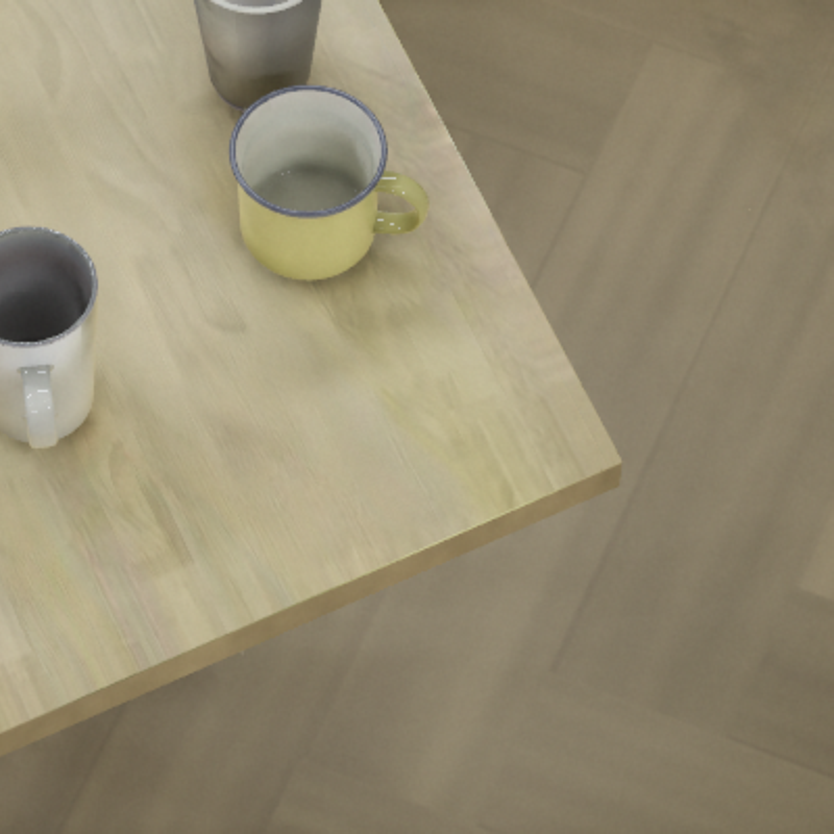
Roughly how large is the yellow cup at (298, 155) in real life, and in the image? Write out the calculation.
Actual span ~ 11.9 cm
Endpoints: (264, 96), (359, 260)
Span in the image = sqrt((359 - 264)**2 + (260 - 96)**2) = 190 px
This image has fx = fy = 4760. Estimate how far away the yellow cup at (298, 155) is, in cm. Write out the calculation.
Distance = focal length * actual span / span in the image = 4760 * 11.9 / 190 = 298.1 cm
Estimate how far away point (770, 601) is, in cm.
359.4
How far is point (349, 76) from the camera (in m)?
3.03
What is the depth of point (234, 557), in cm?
285.6
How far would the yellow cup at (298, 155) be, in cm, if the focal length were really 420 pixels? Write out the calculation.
Distance = focal length * actual span / span in the image = 420 * 11.9 / 190 = 26.3 cm
